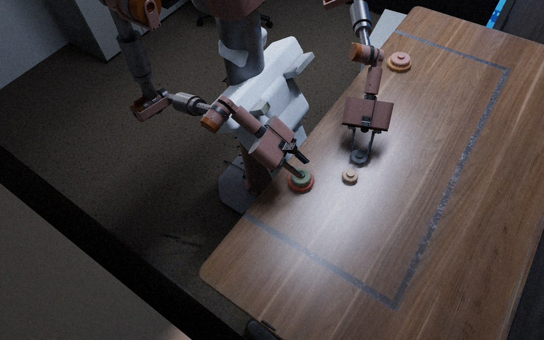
Q1. For the coral stacking ring at (305,188) and the pink stacking ring at (402,61), which is farther from the camera?
1. the pink stacking ring
2. the coral stacking ring
A1. 1.

Q2. Is pixel (467,180) nearer the camera than pixel (254,161), or is it the reverse?
1. pixel (254,161)
2. pixel (467,180)
A2. 2.

Q3. Estimate the distance from the camera to pixel (418,305).
1. 22.6 cm
2. 46.2 cm
3. 94.4 cm
4. 193.0 cm
A3. 3.

Q4. How long would a straight line from the coral stacking ring at (305,188) to pixel (121,163) be?
1. 161.3 cm
2. 86.6 cm
A4. 1.

Q5. camera to pixel (121,163) longer than camera to pixel (449,275)?
1. Yes
2. No
A5. 1.

Q6. Straight-line distance, the pink stacking ring at (402,61) to pixel (449,275)?
1. 56.4 cm
2. 81.7 cm
3. 39.0 cm
A6. 2.

Q7. Estimate how far from the lens pixel (272,275) is.
1. 58.4 cm
2. 33.8 cm
3. 100.9 cm
4. 19.5 cm
A7. 3.

